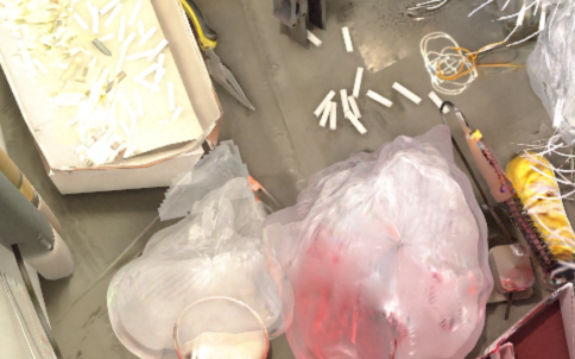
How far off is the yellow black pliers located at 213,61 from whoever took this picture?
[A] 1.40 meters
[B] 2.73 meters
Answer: A
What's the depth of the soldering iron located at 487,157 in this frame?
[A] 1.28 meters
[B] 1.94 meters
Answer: A
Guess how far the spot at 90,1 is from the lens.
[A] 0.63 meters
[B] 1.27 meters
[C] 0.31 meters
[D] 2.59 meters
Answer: B
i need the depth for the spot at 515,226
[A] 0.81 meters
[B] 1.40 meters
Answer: B
